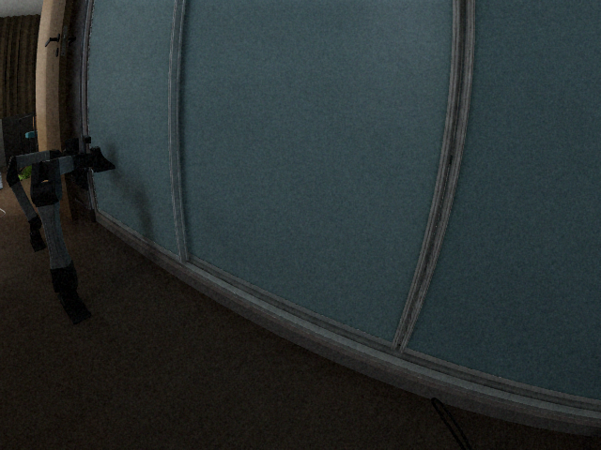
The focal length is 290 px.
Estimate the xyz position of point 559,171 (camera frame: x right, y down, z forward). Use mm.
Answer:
(424, -88, 332)

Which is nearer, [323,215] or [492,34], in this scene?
[492,34]

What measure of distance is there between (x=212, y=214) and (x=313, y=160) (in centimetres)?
36.6

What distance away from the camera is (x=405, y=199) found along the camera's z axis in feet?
1.647

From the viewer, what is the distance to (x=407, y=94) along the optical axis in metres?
0.439

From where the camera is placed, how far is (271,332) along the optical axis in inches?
29.39

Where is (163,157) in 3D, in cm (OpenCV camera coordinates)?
(-41.3, -20.3, 78.8)

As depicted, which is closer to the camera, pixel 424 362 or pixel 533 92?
pixel 533 92

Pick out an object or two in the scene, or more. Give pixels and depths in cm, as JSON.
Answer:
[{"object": "wooden door", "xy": [50, 22], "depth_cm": 93.5}]

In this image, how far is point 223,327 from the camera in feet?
2.441

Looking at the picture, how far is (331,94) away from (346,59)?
0.246ft

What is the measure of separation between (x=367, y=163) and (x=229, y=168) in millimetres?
360

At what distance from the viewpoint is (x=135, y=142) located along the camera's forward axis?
86.1 centimetres

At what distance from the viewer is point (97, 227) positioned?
4.067 ft

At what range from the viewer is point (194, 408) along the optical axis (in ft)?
1.633

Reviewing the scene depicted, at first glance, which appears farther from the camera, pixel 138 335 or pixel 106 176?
pixel 106 176

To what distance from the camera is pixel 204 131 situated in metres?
0.719

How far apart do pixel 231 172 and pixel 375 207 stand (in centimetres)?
37.4
